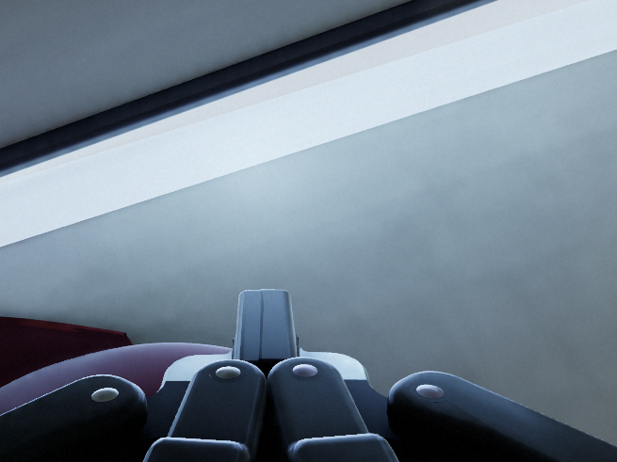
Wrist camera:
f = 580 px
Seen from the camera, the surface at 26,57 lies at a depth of 10.7 centimetres.
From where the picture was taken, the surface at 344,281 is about 19.9 centimetres away.
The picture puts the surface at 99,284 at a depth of 19.8 centimetres.
